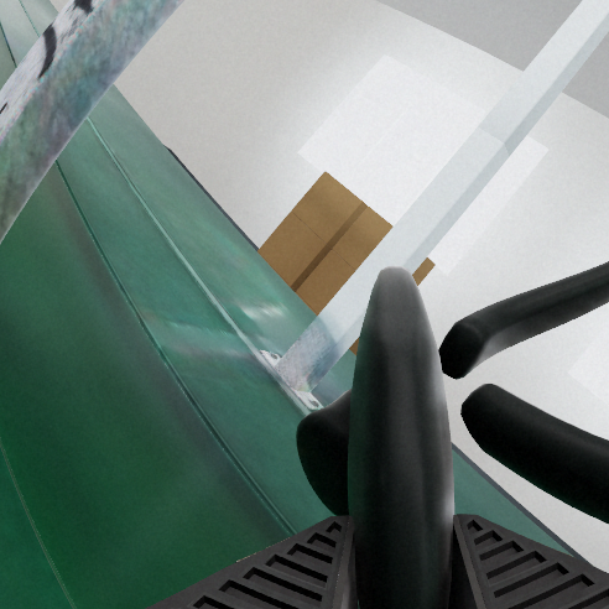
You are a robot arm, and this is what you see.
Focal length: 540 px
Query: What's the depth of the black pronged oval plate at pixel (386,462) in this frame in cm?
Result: 7.7 centimeters
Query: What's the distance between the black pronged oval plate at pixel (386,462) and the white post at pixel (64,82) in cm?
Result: 26.5 centimeters
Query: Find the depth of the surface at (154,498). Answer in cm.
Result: 32.8 centimeters
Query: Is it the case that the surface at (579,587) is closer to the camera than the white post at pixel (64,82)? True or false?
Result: true
